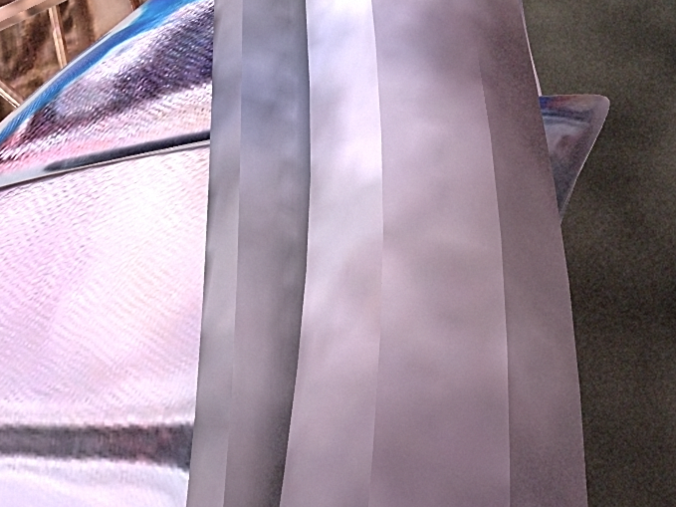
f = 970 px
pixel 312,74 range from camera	129 mm
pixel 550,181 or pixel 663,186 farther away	Pixel 663,186
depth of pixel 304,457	101 mm
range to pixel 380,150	114 mm
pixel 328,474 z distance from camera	98 mm
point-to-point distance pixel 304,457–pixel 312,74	53 mm
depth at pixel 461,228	108 mm
